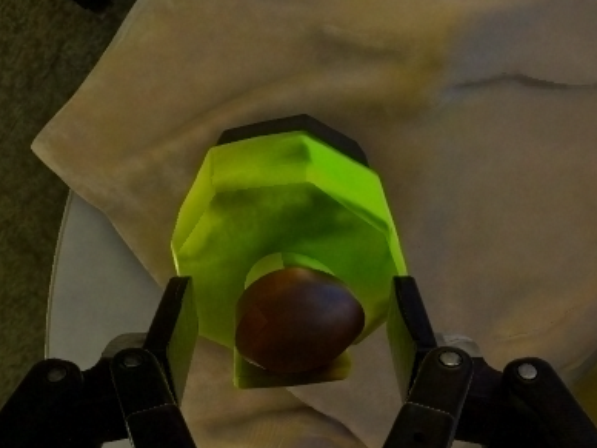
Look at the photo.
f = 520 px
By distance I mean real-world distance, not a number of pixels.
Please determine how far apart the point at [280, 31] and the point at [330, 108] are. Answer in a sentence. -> The point at [330, 108] lies at a distance from the point at [280, 31] of about 3.7 cm.
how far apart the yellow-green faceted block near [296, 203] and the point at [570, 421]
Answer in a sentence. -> distance from the yellow-green faceted block near [296, 203] to the point at [570, 421] is roughly 9.6 cm
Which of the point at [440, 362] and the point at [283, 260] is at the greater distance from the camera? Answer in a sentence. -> Between the point at [283, 260] and the point at [440, 362], the one that lies farther from the camera is the point at [283, 260].
